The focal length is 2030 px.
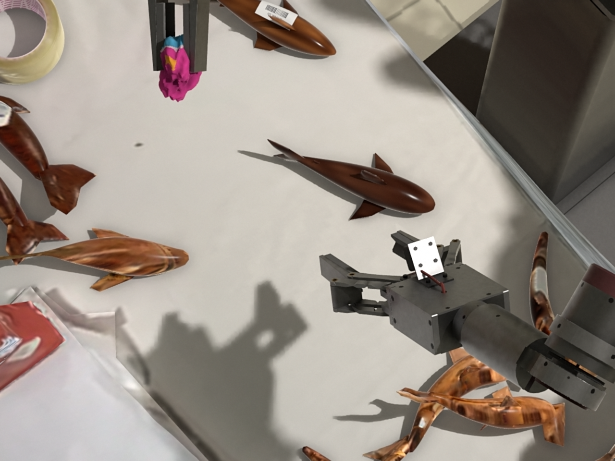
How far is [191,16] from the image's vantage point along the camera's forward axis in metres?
1.827

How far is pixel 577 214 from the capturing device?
2.901 metres

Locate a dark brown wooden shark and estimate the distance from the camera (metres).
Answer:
(380, 183), 2.161 metres

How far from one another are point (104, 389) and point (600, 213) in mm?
1014

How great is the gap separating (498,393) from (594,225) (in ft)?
2.694

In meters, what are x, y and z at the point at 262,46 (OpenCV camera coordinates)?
(-0.050, -0.203, 2.242)

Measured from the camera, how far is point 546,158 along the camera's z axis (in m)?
2.679

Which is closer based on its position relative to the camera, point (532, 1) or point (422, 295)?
point (422, 295)

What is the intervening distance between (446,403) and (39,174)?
501 mm

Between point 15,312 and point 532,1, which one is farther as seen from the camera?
point 532,1

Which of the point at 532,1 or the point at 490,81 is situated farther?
the point at 490,81

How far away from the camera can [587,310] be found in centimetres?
165.3

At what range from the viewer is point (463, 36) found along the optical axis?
9.765ft

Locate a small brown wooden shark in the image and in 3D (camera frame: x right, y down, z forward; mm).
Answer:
[99,251], at (-219, 22, 2142)

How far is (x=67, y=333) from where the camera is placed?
214.9 cm

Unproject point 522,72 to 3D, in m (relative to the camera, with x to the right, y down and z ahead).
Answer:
(0.267, -0.197, 2.527)

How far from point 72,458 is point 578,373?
665mm

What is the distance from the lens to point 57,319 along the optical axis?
215.4 cm

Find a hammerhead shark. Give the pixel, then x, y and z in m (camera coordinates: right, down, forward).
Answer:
(532,415), at (0.232, 0.191, 2.092)

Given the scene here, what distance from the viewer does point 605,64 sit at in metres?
2.320
